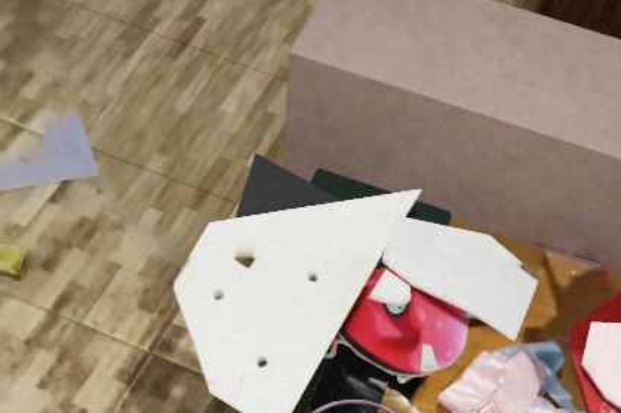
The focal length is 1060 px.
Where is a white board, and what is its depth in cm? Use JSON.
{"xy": [303, 289], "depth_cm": 199.4}
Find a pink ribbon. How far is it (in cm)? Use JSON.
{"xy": [491, 375], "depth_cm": 204.6}
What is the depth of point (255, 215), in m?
2.032
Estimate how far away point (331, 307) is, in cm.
199.9
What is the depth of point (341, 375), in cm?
205.8
